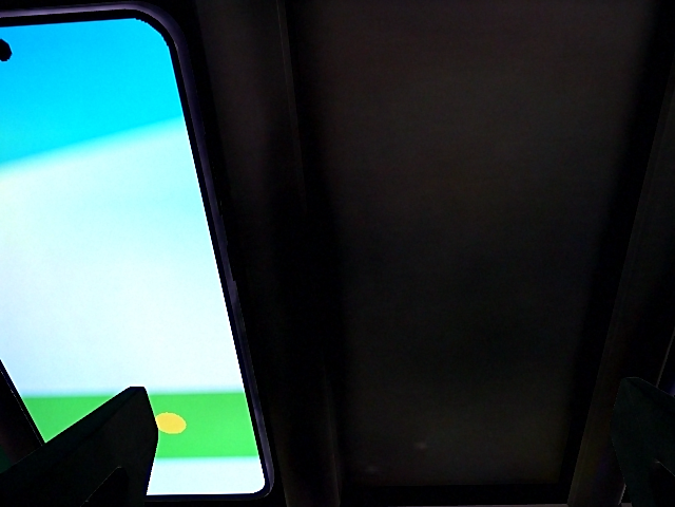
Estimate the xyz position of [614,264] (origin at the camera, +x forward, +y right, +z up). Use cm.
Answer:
(14.6, 7.4, -0.3)

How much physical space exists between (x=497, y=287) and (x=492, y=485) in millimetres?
88

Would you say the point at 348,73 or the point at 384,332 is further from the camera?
the point at 384,332

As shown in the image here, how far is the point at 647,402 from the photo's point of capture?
9.3 cm

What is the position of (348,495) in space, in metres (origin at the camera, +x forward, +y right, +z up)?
(0.201, 0.004, -0.089)

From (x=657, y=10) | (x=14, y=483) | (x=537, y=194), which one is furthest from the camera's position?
(x=537, y=194)

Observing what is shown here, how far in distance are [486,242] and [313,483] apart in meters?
0.105

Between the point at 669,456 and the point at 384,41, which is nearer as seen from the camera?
the point at 669,456

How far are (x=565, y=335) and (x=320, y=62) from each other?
0.348 feet

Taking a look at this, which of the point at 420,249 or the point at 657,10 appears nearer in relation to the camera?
the point at 657,10

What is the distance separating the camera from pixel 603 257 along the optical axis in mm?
149

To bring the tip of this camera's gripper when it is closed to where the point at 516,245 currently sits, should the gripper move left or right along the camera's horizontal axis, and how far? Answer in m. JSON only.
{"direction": "right", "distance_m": 0.040}

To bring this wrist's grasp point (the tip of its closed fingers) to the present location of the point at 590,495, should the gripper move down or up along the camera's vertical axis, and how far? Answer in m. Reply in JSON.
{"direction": "down", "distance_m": 0.053}

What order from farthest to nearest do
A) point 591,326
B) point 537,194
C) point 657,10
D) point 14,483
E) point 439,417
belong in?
point 439,417 → point 591,326 → point 537,194 → point 657,10 → point 14,483

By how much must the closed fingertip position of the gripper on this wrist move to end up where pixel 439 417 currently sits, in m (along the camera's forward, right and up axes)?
(0.075, 0.026, -0.025)

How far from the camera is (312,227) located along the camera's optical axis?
0.470 feet

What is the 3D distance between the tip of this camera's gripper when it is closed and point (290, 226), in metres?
0.051

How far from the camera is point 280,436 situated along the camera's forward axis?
178 mm

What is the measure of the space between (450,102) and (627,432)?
78 millimetres

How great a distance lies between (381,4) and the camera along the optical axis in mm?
118

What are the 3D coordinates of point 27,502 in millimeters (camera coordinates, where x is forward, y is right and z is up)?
(72, -41, -33)

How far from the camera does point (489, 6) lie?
0.117 metres

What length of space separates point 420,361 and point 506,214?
55mm

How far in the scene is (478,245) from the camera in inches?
5.84

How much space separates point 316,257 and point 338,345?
3.3 centimetres

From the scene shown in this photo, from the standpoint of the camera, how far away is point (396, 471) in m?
0.198

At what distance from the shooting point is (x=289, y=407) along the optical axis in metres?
0.171
